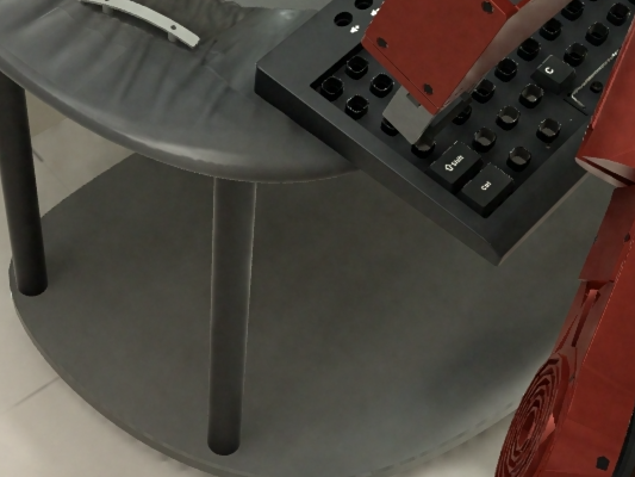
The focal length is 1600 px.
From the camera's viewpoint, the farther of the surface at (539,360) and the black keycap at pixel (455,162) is the surface at (539,360).
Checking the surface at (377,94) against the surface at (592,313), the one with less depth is the surface at (592,313).
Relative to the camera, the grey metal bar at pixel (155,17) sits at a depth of 0.820 meters.
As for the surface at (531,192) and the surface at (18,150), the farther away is the surface at (18,150).
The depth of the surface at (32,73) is 0.807 meters.
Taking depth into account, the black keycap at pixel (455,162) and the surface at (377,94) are 0.058 meters apart.
